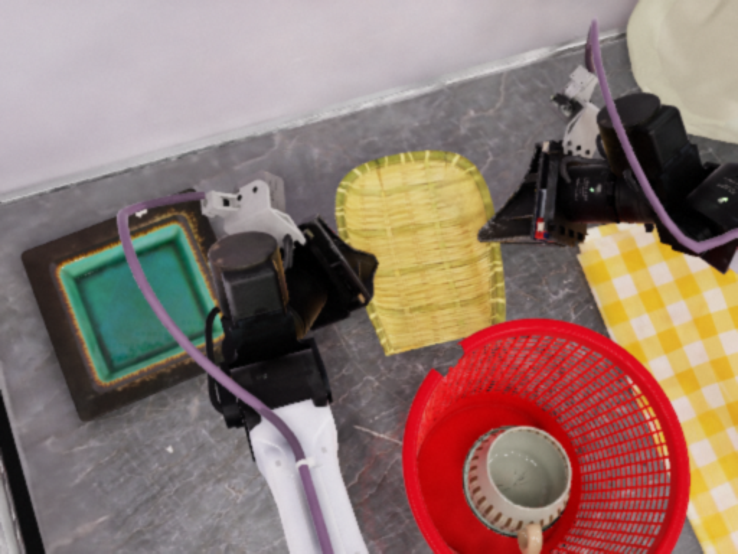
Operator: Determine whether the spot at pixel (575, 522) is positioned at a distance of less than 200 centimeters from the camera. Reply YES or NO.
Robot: YES
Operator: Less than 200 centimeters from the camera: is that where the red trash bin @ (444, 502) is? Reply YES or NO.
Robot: YES
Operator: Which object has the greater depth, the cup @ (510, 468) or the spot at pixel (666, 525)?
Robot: cup @ (510, 468)
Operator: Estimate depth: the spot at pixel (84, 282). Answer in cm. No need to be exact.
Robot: 98
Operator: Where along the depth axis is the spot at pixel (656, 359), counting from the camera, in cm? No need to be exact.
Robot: 102
